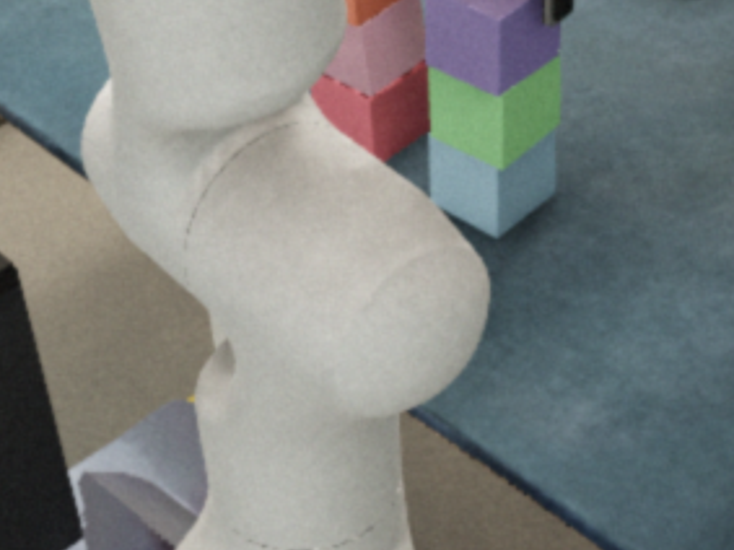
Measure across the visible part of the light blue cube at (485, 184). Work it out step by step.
True size ≈ 9.7 cm
Edges: (430, 186), (554, 183)
Size in the image = √((554 − 430)² + (186 − 183)²) = 124 px
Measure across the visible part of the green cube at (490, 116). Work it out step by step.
True size ≈ 9.7 cm
Edges: (431, 122), (560, 109)
Size in the image = √((560 − 431)² + (122 − 109)²) = 130 px
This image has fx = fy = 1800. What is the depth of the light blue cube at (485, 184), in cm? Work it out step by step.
Distance from the camera = focal length × true size / size in the image = 1800 × 9.7 / 124 = 140.8 cm
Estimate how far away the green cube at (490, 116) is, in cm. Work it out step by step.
Distance from the camera = focal length × true size / size in the image = 1800 × 9.7 / 130 = 134.3 cm
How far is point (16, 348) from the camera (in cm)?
146.4
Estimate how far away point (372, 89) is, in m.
1.423
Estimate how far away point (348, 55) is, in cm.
141.5
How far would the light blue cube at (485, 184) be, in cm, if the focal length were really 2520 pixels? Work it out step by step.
Distance from the camera = focal length × true size / size in the image = 2520 × 9.7 / 124 = 197.1 cm
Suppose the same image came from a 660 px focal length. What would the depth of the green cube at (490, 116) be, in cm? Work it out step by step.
Distance from the camera = focal length × true size / size in the image = 660 × 9.7 / 130 = 49.2 cm
